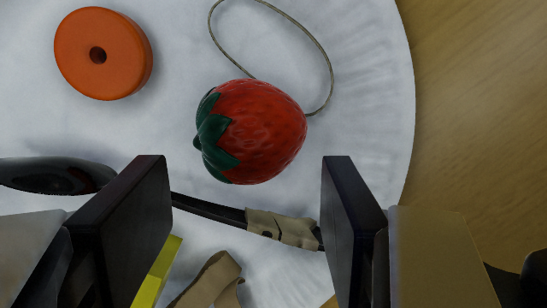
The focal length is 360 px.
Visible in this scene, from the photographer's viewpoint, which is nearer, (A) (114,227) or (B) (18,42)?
(A) (114,227)

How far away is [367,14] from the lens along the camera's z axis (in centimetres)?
14.0

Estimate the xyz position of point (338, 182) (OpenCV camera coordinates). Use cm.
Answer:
(1.4, 0.6, 7.6)

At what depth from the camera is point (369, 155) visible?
158 millimetres

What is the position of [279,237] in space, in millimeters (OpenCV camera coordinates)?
(2, 35, 152)

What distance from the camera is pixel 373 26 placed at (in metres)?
0.14

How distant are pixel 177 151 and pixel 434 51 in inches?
4.84

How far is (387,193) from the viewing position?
0.16 meters

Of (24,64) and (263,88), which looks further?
(24,64)

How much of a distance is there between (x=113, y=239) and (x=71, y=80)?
108 mm

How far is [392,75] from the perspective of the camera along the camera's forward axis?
0.479 ft

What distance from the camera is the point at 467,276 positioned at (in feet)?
0.12

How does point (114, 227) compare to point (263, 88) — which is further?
point (263, 88)

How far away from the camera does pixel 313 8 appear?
14.4 cm

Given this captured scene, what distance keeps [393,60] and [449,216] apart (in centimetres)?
11.0

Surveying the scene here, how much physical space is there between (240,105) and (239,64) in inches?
1.51

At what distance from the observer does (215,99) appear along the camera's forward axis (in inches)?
5.01
